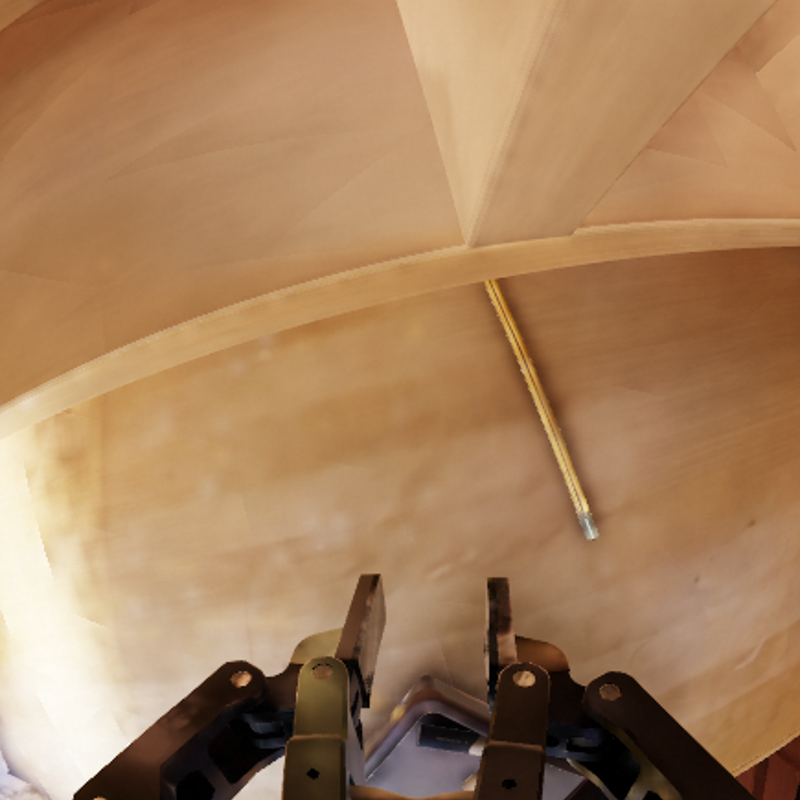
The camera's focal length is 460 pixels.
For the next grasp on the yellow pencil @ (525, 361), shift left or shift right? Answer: Right
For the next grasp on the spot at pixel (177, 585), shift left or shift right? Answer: Left
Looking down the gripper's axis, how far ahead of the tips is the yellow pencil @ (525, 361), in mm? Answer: Approx. 110 mm
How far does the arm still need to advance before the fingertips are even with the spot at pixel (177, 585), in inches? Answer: Approx. 2.2 in
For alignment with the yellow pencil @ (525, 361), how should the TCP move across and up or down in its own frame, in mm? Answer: 39 mm right and 56 mm up
